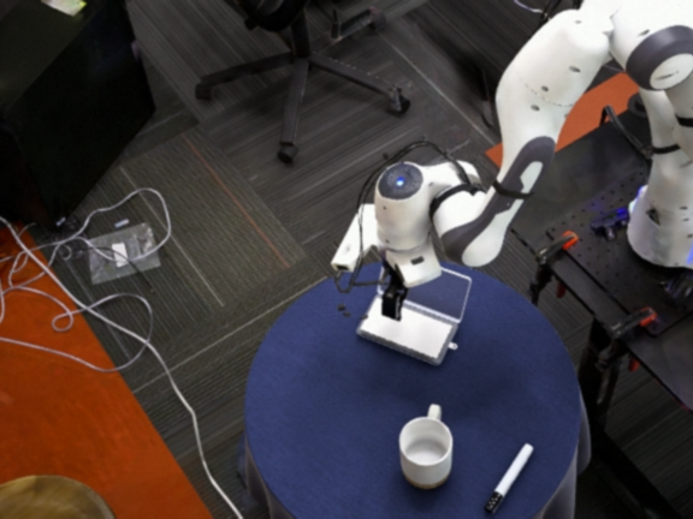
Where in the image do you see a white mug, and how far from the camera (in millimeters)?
(428, 471), 1880 millimeters

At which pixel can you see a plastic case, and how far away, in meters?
(454, 285), 2.104 meters

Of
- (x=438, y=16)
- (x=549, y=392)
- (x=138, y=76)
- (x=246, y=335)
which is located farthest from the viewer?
(x=438, y=16)

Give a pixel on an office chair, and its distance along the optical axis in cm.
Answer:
[303,57], 339.9 cm

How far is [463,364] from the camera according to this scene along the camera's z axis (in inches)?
82.24

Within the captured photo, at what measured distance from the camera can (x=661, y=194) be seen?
6.555 feet

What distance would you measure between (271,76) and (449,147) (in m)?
0.62

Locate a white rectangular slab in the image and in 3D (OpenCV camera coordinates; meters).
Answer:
[416, 333], at (0.130, 0.137, 2.107)

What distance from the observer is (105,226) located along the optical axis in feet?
10.65

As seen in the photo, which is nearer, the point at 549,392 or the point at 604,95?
the point at 549,392

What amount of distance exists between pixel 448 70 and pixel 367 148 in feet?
1.28

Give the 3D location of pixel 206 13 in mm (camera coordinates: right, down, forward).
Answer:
(-459, -806, 3717)

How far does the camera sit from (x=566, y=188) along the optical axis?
7.521ft

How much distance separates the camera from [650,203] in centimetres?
204.6

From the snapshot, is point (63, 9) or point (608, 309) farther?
point (63, 9)

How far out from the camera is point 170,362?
9.775ft

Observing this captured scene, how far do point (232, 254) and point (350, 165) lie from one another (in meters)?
0.45

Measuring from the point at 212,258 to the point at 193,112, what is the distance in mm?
558

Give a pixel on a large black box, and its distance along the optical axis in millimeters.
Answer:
(57, 99), 2989 millimeters

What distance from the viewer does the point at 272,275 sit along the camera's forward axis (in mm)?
3115

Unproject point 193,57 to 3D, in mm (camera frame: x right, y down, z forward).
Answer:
(-488, -645, 3609)

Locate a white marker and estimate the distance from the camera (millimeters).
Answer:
(511, 472), 1946 millimeters

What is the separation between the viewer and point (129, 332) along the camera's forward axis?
3.03 metres
